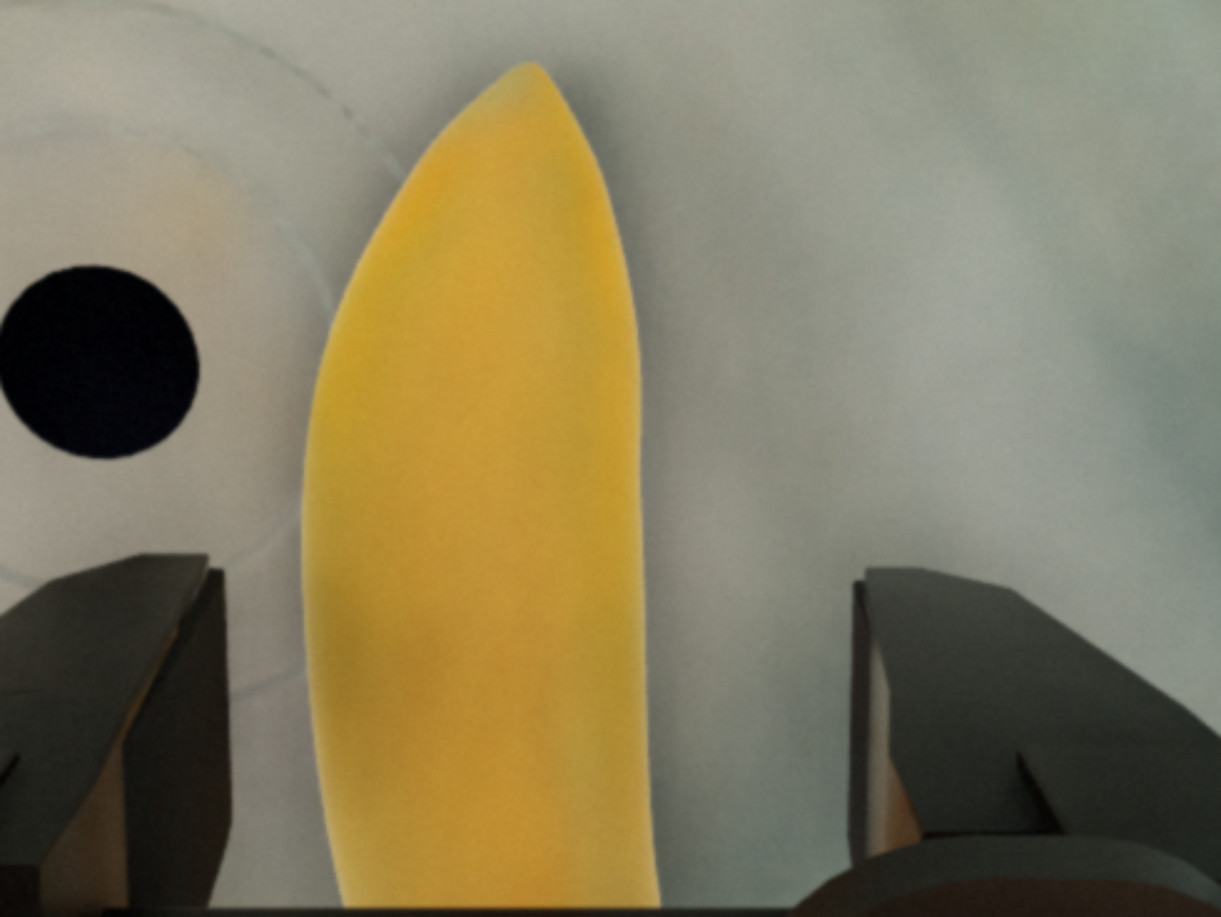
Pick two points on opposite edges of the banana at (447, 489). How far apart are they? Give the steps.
Actual size ≈ 2.6 cm
Edge pixels: (301, 495), (639, 482)
Size in the image = sqrt((639 - 301)^2 + (495 - 482)^2) = 338 px
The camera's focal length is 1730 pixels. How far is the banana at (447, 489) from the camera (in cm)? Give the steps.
Distance = focal length * actual size / size in the image = 1730 * 2.6 / 338 = 13.3 cm
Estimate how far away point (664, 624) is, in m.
0.157
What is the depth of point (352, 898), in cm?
13.5
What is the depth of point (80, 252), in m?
0.153
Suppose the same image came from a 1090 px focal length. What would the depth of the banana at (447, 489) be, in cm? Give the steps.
Distance = focal length * actual size / size in the image = 1090 * 2.6 / 338 = 8.4 cm
